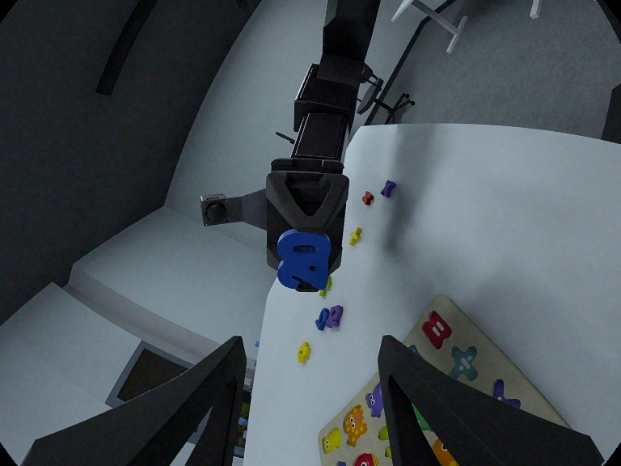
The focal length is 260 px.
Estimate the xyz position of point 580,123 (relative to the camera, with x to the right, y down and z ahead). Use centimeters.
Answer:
(117.5, -47.8, 60.1)

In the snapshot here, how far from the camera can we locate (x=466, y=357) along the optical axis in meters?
0.145

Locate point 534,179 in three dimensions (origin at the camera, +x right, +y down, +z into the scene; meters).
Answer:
(0.174, -0.042, 0.145)

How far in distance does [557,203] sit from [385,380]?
16.7 cm

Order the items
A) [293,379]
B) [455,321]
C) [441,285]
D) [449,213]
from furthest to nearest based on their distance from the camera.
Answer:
[293,379]
[449,213]
[441,285]
[455,321]

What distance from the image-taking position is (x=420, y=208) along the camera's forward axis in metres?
0.293

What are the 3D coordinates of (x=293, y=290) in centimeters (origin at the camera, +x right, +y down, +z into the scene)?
(-4.5, 15.7, 68.7)

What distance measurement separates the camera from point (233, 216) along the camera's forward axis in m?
0.243

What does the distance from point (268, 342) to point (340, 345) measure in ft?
1.437

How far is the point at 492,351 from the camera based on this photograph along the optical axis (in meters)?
0.125

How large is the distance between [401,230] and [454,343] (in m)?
0.179

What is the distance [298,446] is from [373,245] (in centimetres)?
31.7

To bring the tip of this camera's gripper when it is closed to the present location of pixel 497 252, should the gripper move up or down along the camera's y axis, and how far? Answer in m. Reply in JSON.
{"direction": "up", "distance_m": 0.028}

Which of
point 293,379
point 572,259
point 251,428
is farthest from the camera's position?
point 251,428

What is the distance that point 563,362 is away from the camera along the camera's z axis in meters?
0.079

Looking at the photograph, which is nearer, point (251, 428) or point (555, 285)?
point (555, 285)

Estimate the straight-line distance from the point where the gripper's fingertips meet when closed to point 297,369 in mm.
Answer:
386

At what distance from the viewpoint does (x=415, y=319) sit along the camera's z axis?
0.220 meters

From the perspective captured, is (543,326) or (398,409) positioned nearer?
(398,409)

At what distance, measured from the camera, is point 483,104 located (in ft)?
4.427

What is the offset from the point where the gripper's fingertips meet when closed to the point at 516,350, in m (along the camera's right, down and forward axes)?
(0.127, 0.031, 0.025)

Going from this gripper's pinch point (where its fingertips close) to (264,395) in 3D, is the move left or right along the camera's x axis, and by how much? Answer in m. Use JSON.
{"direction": "left", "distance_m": 0.106}

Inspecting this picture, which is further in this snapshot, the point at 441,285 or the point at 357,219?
the point at 357,219

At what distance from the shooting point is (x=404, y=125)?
44.6cm

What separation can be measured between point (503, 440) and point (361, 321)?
29.7cm

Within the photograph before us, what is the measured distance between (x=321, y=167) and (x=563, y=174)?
0.204 metres

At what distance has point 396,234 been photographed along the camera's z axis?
0.324 m
